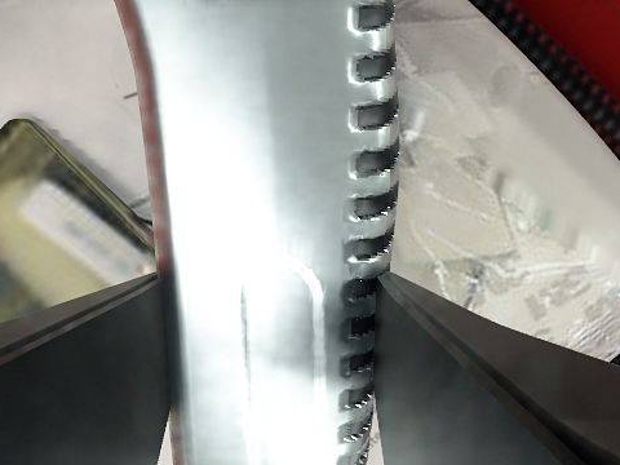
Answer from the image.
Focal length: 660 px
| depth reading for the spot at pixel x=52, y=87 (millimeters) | 133 |
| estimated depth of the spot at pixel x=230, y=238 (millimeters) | 83 |
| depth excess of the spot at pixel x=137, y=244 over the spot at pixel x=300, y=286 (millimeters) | 47 |
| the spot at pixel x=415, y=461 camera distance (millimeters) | 62 |
